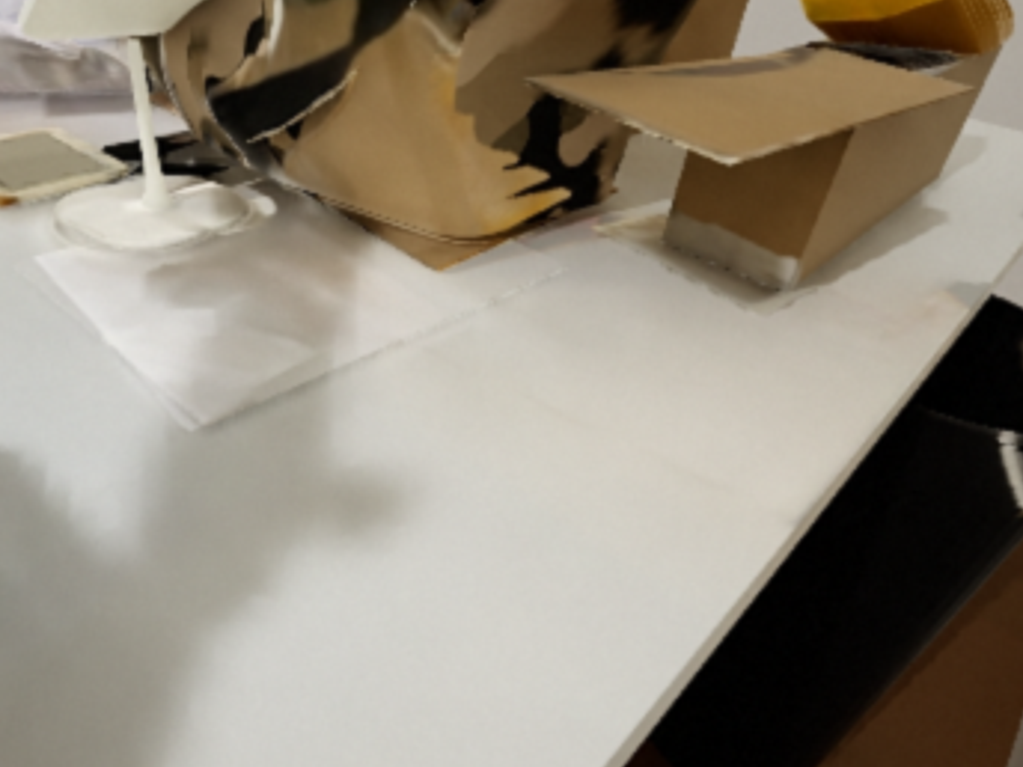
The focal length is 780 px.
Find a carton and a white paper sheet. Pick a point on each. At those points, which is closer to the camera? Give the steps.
Carton: pixel (780, 215), depth: about 53.2 cm
White paper sheet: pixel (292, 319), depth: about 46.0 cm
Comparison: 46.0 < 53.2
Closer to the camera: white paper sheet
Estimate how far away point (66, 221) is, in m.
0.533
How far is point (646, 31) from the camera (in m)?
0.514
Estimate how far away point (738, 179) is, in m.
0.543
